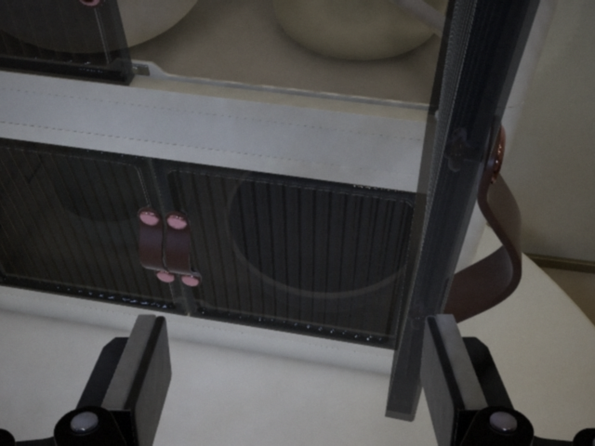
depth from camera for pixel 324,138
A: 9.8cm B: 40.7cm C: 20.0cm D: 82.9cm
B: 40.7cm

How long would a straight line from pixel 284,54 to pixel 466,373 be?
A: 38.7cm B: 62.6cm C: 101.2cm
A: 38.7cm

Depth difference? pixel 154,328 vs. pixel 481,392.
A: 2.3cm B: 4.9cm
A: 2.3cm

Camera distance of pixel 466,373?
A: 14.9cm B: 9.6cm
A: 14.9cm

